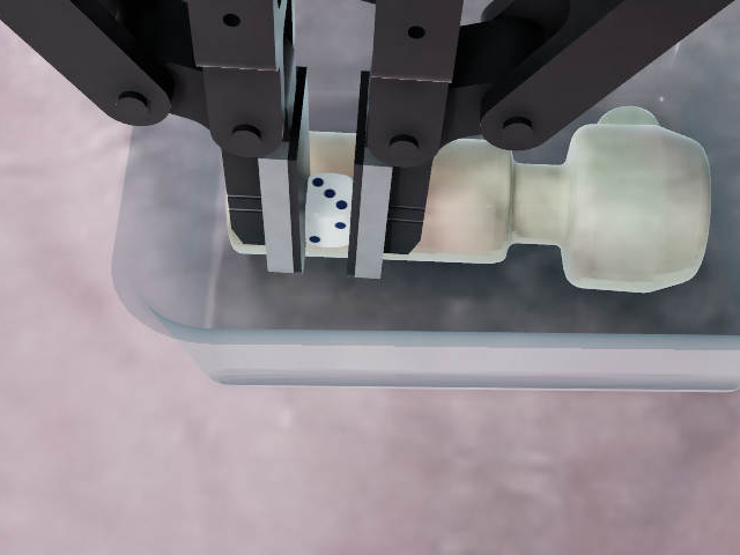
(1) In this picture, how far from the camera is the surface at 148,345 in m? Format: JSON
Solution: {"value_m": 0.271}
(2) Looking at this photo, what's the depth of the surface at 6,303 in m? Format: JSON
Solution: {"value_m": 0.277}
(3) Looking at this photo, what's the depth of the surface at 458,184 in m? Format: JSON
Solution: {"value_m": 0.258}
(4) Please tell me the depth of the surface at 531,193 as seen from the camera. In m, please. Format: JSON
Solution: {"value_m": 0.262}
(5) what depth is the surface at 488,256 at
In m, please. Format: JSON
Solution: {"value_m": 0.265}
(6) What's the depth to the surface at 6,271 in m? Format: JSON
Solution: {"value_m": 0.283}
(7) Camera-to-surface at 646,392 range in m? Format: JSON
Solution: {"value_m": 0.268}
